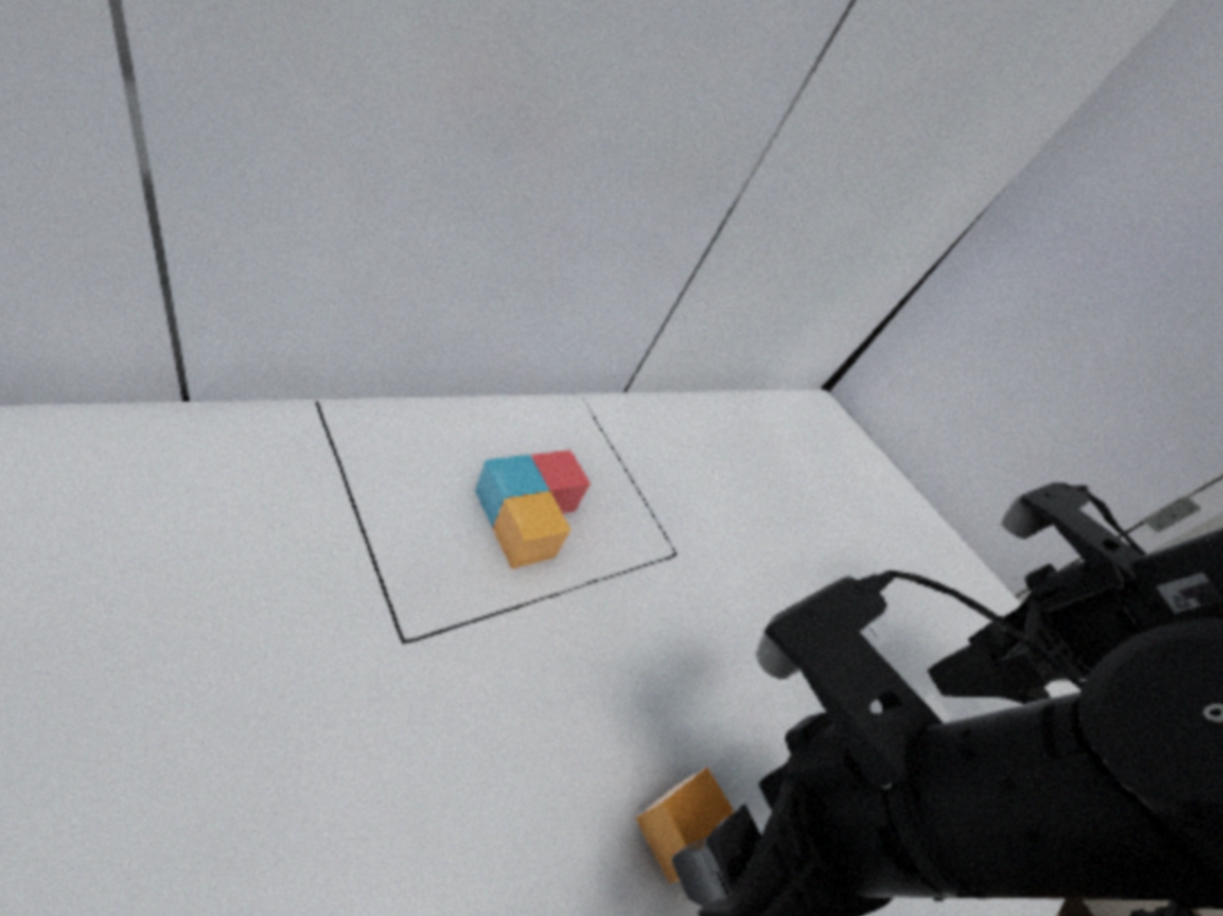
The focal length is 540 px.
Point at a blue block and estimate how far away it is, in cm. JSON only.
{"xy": [506, 477], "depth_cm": 42.3}
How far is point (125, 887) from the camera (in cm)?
23.3
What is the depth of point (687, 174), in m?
0.43
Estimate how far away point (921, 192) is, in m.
0.59
